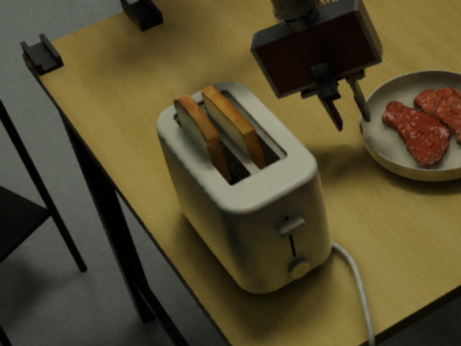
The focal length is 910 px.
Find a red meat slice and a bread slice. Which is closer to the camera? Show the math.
Red meat slice: pixel (423, 126), depth ≈ 128.9 cm
Bread slice: pixel (235, 119), depth ≈ 106.8 cm
Comparison: 106.8 < 128.9
Closer: bread slice
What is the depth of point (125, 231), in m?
1.81
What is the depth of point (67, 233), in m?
2.04
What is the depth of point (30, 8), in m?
2.86
